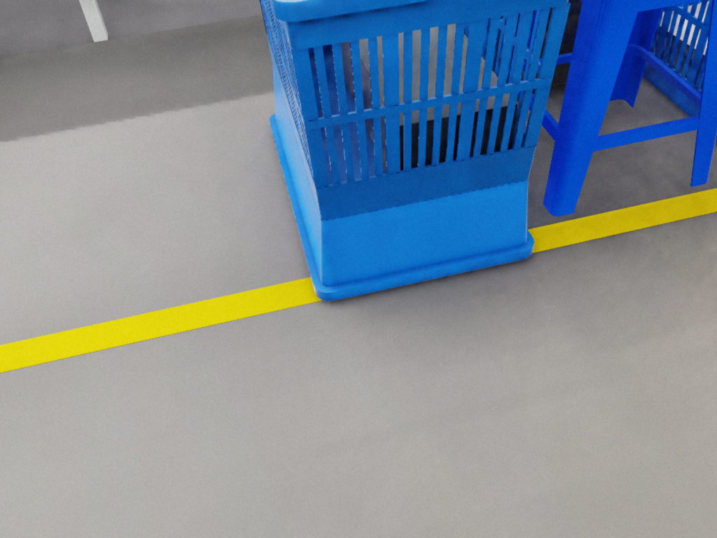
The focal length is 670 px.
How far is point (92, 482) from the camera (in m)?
0.99
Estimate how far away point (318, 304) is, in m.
1.21
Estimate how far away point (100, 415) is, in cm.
106.6
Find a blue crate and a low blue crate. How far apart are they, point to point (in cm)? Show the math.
Blue crate: at (310, 100), depth ~ 93.5 cm
Low blue crate: at (397, 244), depth ~ 117.4 cm
Difference across the image ~ 23.4 cm
Depth difference = 117.4 - 93.5 = 23.9 cm
Straight-line distance = sqrt(difference across the image**2 + depth difference**2) = sqrt(23.4**2 + 23.9**2) = 33.4 cm
